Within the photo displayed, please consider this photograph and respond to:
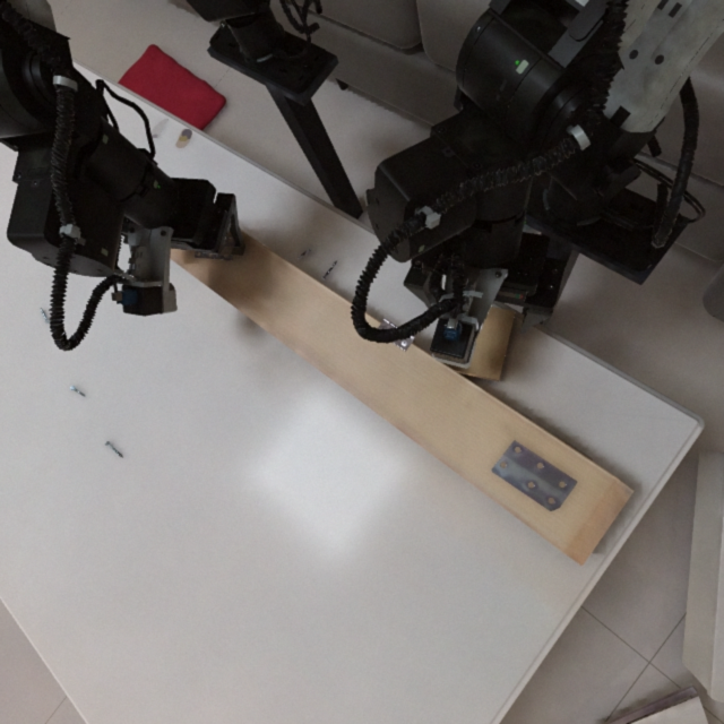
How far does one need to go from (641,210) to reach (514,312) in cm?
16.5

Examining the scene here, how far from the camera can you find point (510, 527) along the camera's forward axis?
45.7 cm

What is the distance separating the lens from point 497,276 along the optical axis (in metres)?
0.380

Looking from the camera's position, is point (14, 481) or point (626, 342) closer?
point (14, 481)

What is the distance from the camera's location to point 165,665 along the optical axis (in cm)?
51.8

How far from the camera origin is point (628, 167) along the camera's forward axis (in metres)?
0.359

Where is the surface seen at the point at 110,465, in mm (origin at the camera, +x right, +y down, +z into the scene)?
(-337, 139, 598)

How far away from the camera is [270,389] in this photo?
561 mm

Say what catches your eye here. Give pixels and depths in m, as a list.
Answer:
- long light wooden plank (320, 315): 0.496 m

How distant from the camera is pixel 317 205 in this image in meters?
0.604

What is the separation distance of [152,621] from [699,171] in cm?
93.8

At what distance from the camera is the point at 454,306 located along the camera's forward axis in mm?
351

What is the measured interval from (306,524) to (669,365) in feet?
2.442

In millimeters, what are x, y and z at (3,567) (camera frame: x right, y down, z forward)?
(-486, 278, 606)

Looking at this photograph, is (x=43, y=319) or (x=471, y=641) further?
(x=43, y=319)

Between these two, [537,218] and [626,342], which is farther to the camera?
[626,342]

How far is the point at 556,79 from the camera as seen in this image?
23.7 cm

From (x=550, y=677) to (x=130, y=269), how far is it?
0.918 meters
